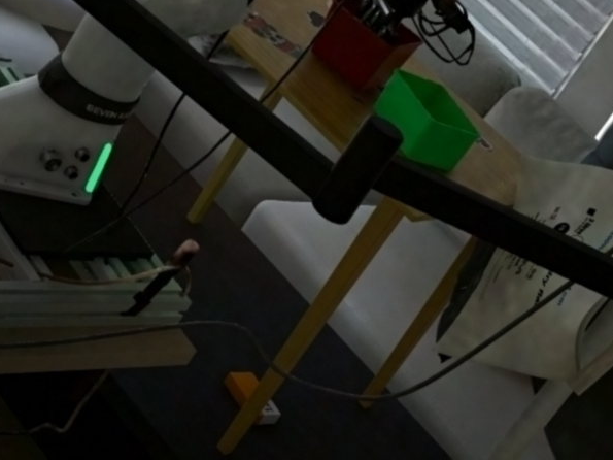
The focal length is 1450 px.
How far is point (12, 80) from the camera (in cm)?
203.9
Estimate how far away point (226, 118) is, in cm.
100.3
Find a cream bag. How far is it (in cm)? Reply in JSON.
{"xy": [568, 190], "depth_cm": 212.5}
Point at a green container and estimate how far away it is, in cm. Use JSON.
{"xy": [427, 133], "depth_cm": 212.7}
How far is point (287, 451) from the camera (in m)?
2.322
